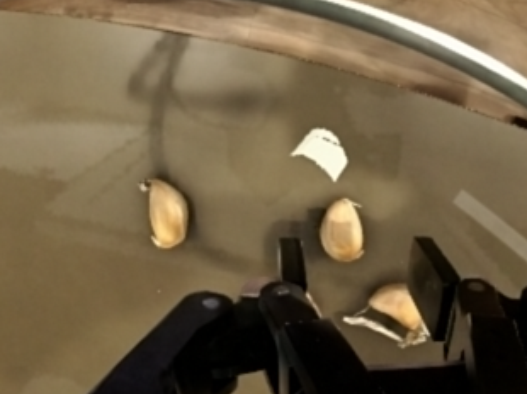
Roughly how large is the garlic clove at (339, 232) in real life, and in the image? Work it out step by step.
Actual span ≈ 2.8 cm
Edges: (333, 204), (345, 261)
Apparent span = √((345 − 333)² + (261 − 204)²) = 58 px
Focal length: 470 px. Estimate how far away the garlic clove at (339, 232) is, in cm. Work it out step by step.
Distance = focal length × actual span / apparent span = 470 × 2.8 / 58 = 22.7 cm
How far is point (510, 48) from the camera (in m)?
1.04
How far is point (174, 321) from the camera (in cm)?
10.7
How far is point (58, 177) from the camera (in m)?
0.21
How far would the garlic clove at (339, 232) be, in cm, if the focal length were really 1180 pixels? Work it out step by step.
Distance = focal length × actual span / apparent span = 1180 × 2.8 / 58 = 57.0 cm
